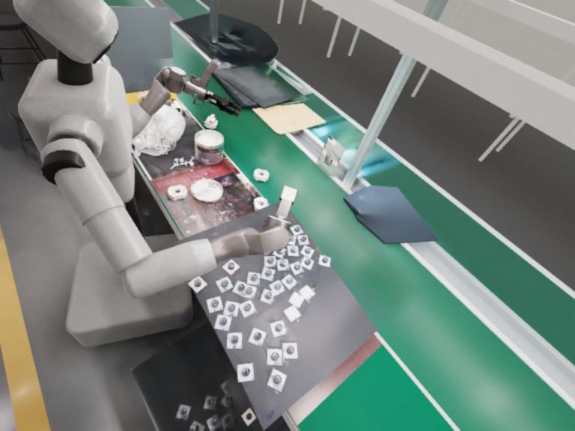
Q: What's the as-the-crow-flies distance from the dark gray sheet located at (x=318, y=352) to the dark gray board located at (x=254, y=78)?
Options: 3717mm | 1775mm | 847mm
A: 1775mm
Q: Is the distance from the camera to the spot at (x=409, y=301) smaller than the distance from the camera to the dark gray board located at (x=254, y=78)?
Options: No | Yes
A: Yes
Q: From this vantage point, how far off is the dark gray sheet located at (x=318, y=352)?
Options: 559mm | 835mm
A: 835mm
